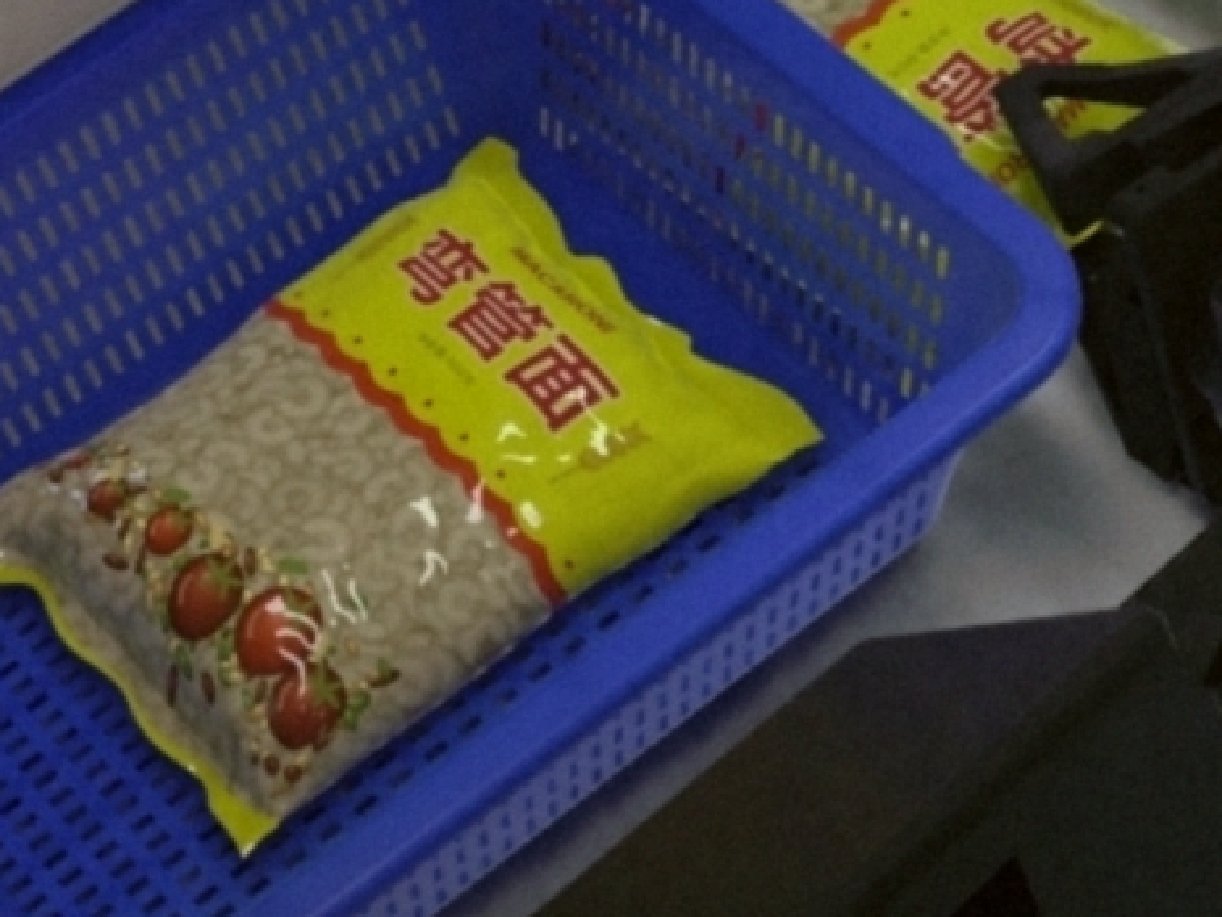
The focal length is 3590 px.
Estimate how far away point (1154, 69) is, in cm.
95.3
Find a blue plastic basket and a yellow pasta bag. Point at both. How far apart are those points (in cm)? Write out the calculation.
Blue plastic basket: pixel (1010, 308), depth: about 90.3 cm
Yellow pasta bag: pixel (237, 545), depth: about 96.4 cm
Offset in the image plane: about 20.6 cm
Depth offset = 96.4 - 90.3 = 6.1 cm
Total distance = sqrt(offset in the image plane^2 + depth offset^2) = sqrt(20.6^2 + 6.1^2) = 21.5 cm
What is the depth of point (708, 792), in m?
0.713
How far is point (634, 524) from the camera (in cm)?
97.0
